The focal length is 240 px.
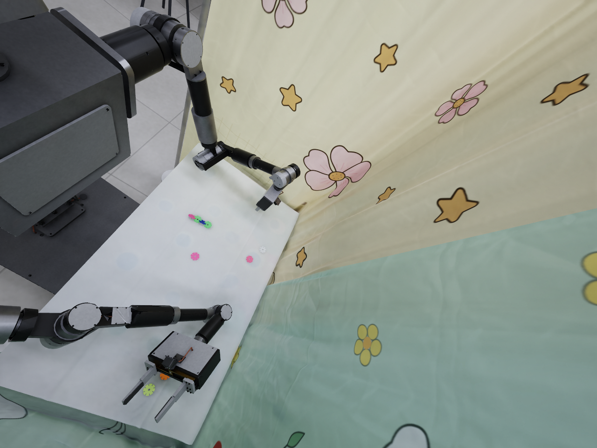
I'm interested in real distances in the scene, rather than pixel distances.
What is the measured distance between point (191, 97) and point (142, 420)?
3.254ft

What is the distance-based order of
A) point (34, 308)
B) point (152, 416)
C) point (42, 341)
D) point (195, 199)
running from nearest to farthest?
1. point (42, 341)
2. point (152, 416)
3. point (195, 199)
4. point (34, 308)

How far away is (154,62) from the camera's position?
55.8 centimetres

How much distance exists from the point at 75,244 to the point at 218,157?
781 millimetres

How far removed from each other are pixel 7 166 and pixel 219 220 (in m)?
0.699

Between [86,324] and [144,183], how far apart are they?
4.514 ft

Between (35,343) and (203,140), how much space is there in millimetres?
770

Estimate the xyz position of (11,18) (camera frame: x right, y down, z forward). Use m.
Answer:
(-0.293, -0.210, 0.244)

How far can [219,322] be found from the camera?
2.360 ft

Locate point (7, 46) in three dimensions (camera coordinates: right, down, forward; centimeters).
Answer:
(-43.4, -26.4, 35.6)

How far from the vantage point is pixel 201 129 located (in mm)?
799

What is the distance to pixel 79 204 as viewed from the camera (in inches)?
43.96

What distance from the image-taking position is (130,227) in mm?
874

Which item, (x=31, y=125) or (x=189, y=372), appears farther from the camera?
(x=189, y=372)

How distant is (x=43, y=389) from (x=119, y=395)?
18.5 centimetres

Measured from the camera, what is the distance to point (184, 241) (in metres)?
0.954

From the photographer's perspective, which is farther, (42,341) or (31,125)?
(42,341)

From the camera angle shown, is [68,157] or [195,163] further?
[195,163]

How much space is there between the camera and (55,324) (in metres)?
0.497

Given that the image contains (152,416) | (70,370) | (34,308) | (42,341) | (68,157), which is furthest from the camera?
(34,308)

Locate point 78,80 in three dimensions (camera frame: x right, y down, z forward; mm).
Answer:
(-360, -236, 391)

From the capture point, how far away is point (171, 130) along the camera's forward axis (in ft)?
6.046

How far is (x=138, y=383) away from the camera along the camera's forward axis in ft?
1.801
